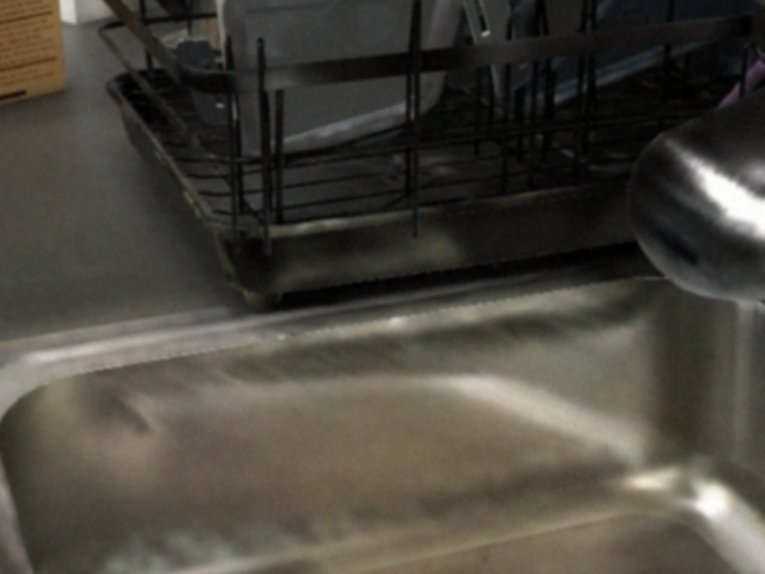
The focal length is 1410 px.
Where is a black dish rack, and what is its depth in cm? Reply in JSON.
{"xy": [415, 184], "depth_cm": 63.0}
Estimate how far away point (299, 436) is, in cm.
67.8
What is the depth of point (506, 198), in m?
0.661
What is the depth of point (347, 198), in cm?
67.8
